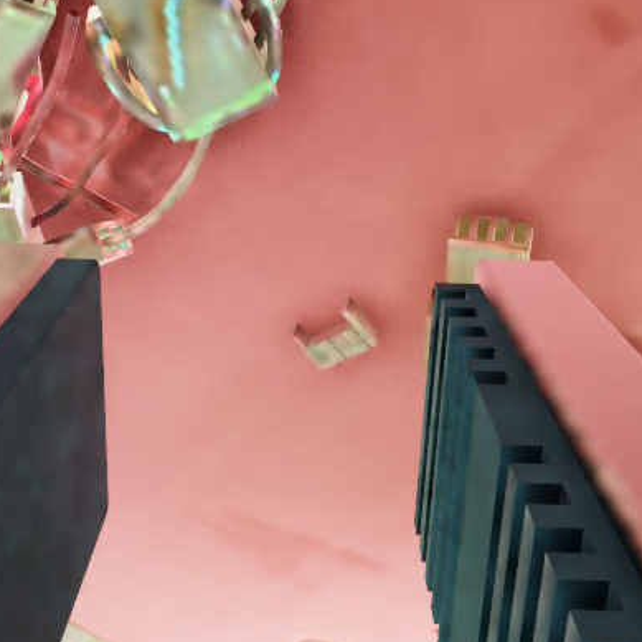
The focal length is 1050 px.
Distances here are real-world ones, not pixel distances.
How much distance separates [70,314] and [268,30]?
0.185 ft

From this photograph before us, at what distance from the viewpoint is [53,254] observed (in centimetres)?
7.6

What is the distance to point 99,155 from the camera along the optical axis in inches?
4.96

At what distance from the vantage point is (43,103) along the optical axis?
0.122m

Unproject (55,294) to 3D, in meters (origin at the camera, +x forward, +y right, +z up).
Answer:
(0.069, -0.017, 0.002)

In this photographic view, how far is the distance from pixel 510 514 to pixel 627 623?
0.011 meters

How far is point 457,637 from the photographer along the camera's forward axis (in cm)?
6.1

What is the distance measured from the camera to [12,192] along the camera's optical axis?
0.434ft

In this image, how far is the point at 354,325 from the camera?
0.485 feet

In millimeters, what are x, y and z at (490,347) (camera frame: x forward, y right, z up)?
(64, 10, -2)

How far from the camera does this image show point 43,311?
6.5cm

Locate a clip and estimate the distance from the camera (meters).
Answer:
(327, 342), 0.151 meters

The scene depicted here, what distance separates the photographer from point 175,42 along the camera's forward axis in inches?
4.41
